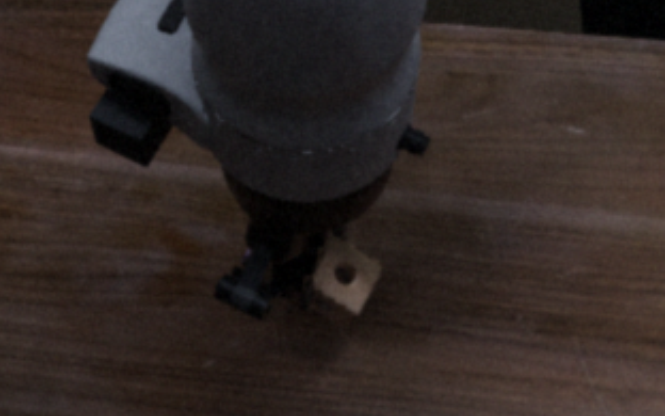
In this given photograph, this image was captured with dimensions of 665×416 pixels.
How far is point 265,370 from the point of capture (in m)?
0.862

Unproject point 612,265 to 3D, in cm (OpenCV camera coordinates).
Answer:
(14.6, 3.0, 85.2)

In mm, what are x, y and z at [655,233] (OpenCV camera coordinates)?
(169, 14, 856)

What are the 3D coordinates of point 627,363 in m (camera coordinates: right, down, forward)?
(0.149, 0.079, 0.827)

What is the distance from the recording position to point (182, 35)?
2.095 feet

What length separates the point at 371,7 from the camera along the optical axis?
0.525 m

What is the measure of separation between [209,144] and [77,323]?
0.290m

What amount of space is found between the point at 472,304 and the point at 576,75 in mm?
147

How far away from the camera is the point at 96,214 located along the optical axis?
0.925 m

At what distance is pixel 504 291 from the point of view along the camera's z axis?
2.811 feet

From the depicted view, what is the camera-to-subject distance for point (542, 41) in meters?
0.920

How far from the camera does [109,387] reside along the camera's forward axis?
875 millimetres

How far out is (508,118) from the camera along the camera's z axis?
2.960 feet

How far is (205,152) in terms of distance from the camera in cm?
92.9

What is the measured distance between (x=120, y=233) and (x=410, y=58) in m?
0.354
